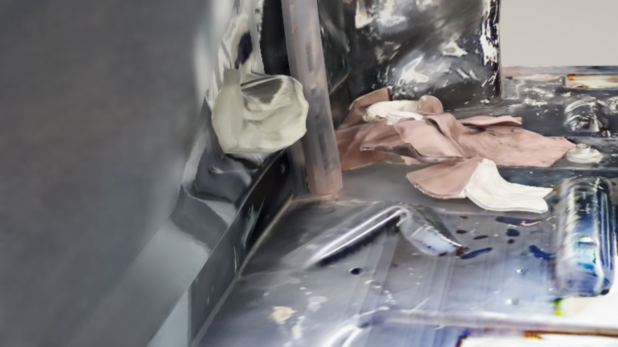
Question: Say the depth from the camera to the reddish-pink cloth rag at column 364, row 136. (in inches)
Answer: 39.0

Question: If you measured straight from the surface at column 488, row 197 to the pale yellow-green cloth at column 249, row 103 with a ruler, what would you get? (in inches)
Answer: 8.7

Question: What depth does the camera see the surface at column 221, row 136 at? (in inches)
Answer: 30.7

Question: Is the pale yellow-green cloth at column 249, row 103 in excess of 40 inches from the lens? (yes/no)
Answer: No

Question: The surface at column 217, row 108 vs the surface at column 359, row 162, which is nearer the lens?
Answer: surface at column 217, row 108

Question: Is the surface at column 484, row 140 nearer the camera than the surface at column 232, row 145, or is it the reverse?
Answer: surface at column 232, row 145

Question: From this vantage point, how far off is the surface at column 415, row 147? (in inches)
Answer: 37.2

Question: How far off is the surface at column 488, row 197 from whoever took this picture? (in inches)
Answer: 34.8

